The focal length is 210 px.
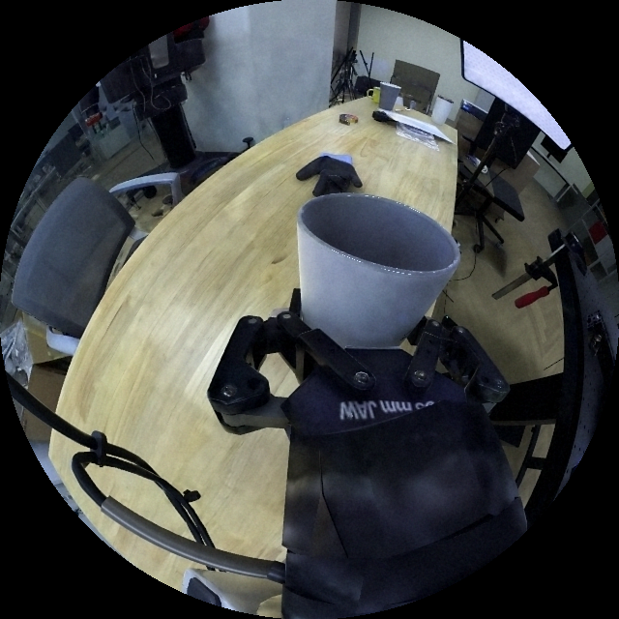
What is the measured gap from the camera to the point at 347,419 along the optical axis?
0.066 metres

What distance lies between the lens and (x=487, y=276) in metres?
1.110

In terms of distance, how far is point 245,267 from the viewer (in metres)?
0.295

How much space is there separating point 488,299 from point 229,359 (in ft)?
5.047

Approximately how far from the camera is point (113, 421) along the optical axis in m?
0.202

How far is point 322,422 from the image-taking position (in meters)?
0.065

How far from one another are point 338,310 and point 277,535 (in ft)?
1.002

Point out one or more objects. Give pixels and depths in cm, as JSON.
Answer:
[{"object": "mug", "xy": [347, 250], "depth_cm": 14.9}, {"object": "white tumbler", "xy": [439, 111], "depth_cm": 55.7}, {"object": "grey chair", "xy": [80, 270], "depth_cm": 38.1}, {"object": "black glove", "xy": [335, 174], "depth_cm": 35.3}, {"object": "black chair", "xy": [508, 198], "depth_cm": 80.4}]

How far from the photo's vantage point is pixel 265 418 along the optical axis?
73 millimetres

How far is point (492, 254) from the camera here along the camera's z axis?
3.886 feet

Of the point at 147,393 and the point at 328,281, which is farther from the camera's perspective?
the point at 147,393

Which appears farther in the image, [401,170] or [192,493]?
[401,170]

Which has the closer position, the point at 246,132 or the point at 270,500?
the point at 270,500

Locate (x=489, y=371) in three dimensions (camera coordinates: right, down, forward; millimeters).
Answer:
(93, 32, 80)

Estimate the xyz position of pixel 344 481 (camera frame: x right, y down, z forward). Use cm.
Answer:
(0.8, 3.7, 3.5)

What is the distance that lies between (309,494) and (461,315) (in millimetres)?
1294

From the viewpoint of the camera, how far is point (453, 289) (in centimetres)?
105.9

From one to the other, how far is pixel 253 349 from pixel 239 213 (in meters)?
0.306
